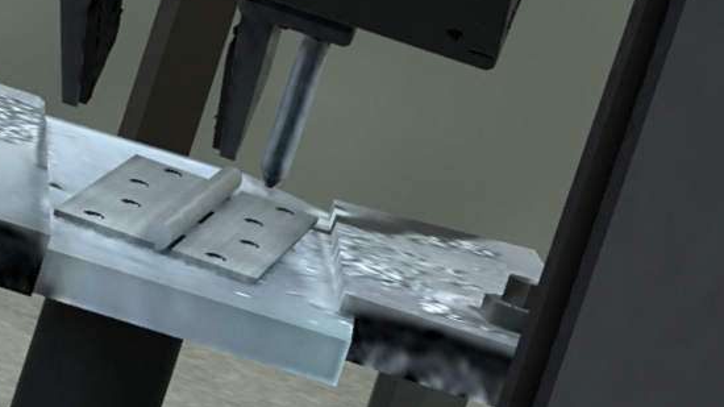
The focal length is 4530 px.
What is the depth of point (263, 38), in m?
1.04
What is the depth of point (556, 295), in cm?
47.1
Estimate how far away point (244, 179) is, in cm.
134.0
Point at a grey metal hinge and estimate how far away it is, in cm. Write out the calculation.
Position in the image: (250, 240)
Edges: (101, 176), (296, 243)
Size in the image = √((296 - 101)² + (243 - 176)²) = 206 px
Actual size ≈ 5.7 cm
Distance = focal length × actual size / size in the image = 4530 × 5.7 / 206 = 125.3 cm
